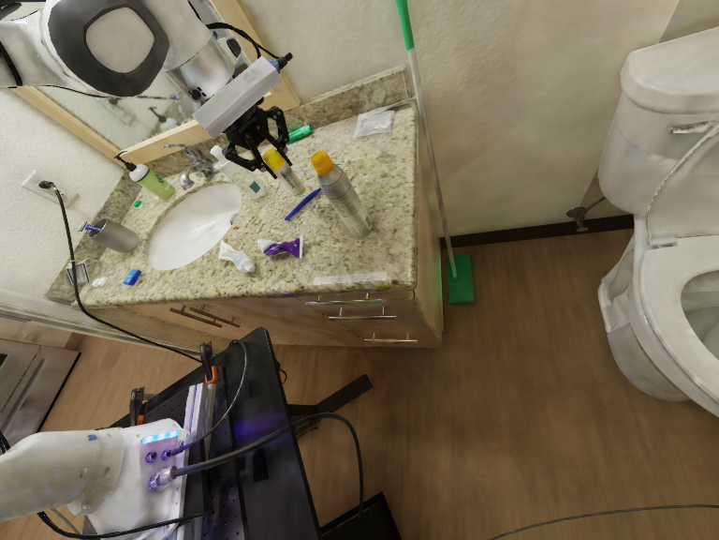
Prompt: Please tell me the depth of the spot at (717,97) as seen from the camera.
[A] 26.2 centimeters
[B] 155.2 centimeters
[C] 85.8 centimeters
[D] 47.4 centimeters
Response: [D]

Prompt: The spot at (684,55) is how far from the camera?
[A] 52.2 centimeters
[B] 94.3 centimeters
Response: [A]

Prompt: For the clear bottle at (250,189) and the grey spray can at (350,208), which is farther from the camera?
[A] the clear bottle
[B] the grey spray can
Response: [A]

Prompt: Could you estimate how far the white sunscreen bottle at (295,187) is from the camera?
[A] 93.6 centimeters
[B] 59.3 centimeters
Response: [B]

